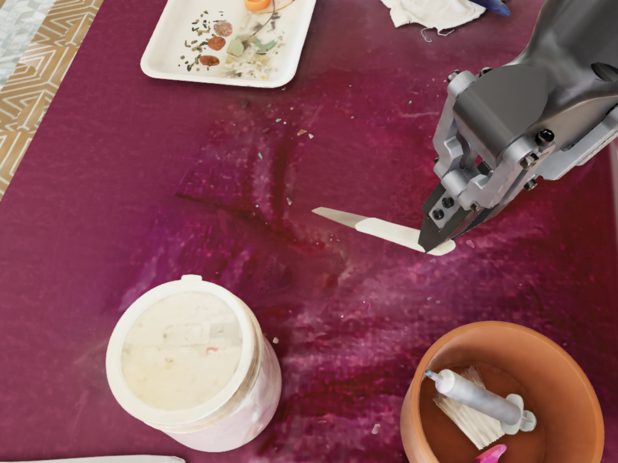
Along the camera's viewing axis, the white tray at [288, 33] is six hundred twenty-seven millimetres out.
Between the plastic syringe at [498, 410] and point [97, 32], the object deeper in the scene is point [97, 32].
From the look of it, point [593, 289] is four hundred fifty-five millimetres from the camera.
